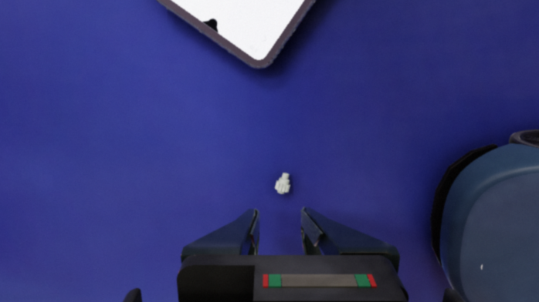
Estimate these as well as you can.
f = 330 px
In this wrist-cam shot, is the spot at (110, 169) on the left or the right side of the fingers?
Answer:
left
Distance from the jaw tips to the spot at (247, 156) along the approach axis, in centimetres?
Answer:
3.7 cm
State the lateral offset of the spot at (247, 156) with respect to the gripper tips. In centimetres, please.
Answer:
left: 2.0 cm
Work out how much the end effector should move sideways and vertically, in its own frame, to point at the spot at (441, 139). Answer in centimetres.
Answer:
right: 10.5 cm, then up: 3.7 cm
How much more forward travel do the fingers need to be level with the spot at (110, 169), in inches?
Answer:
1.4 in
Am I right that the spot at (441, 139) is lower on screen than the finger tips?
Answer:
no
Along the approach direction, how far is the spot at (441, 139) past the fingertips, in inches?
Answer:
1.5 in
